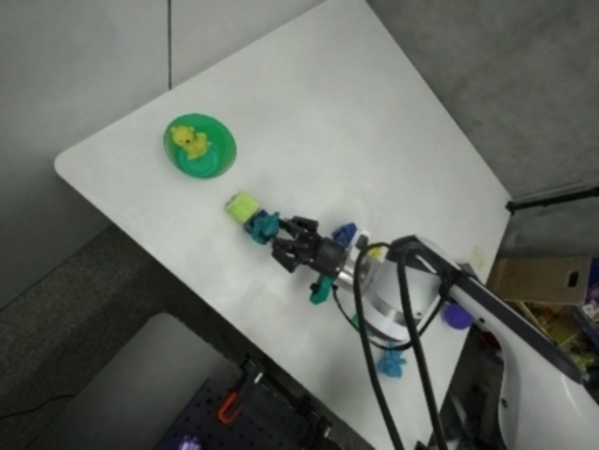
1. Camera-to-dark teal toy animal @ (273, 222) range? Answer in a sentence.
The distance between the camera and the dark teal toy animal @ (273, 222) comes out to 52.3 cm.
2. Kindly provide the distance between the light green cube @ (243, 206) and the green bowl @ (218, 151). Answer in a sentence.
The estimated distance from the green bowl @ (218, 151) to the light green cube @ (243, 206) is 16.3 cm.
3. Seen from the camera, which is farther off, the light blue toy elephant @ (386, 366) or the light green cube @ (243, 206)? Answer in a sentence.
Measured from the camera, the farther of the light blue toy elephant @ (386, 366) and the light green cube @ (243, 206) is the light blue toy elephant.
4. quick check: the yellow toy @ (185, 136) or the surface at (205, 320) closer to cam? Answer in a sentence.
In this photo, of the yellow toy @ (185, 136) and the surface at (205, 320), the one closer to the camera is the yellow toy @ (185, 136).
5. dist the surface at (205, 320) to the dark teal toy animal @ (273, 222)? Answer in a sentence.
distance from the surface at (205, 320) to the dark teal toy animal @ (273, 222) is roughly 85.4 cm
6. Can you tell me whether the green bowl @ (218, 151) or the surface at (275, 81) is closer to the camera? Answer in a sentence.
Of the green bowl @ (218, 151) and the surface at (275, 81), the camera is closer to the green bowl @ (218, 151).
